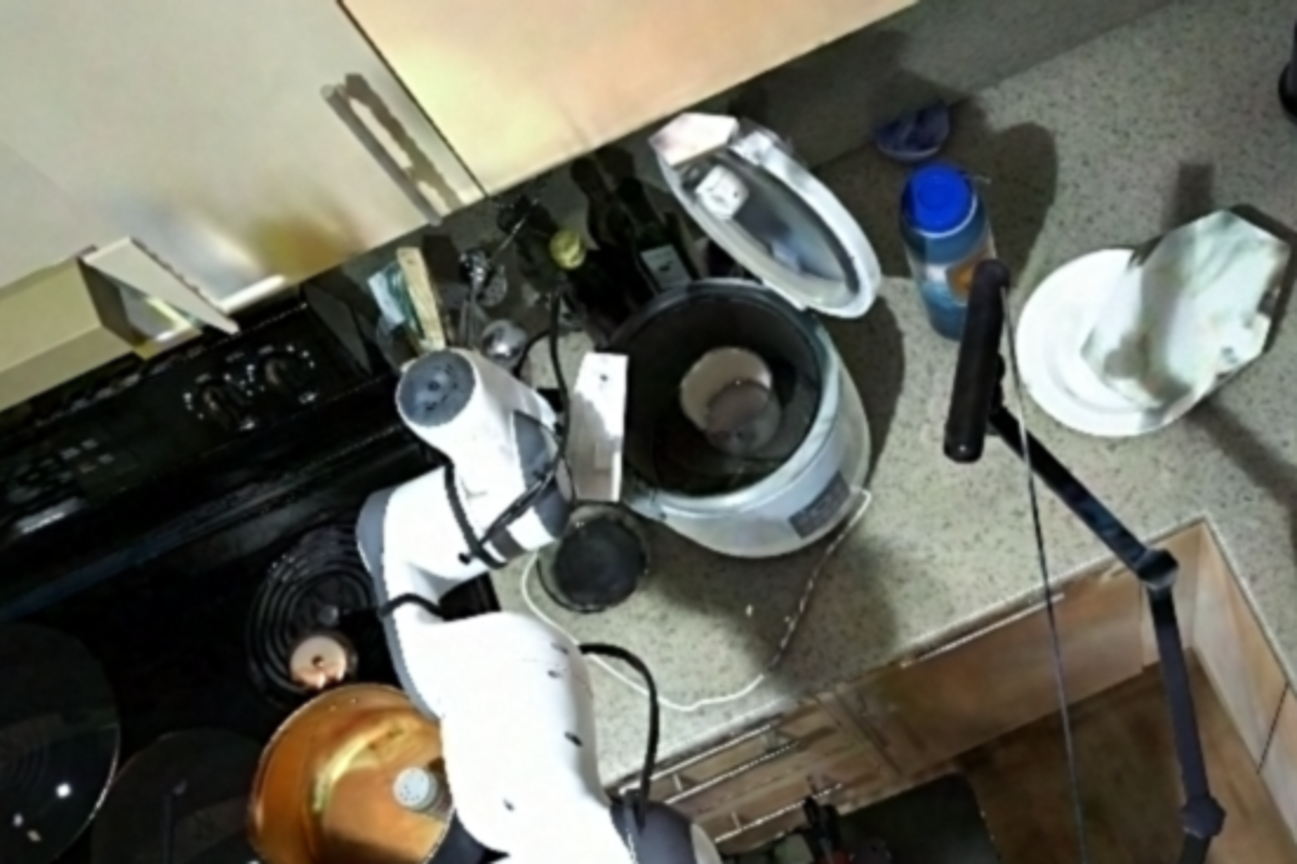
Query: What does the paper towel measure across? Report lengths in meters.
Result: 0.18
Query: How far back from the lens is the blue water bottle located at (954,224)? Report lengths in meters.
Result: 1.75
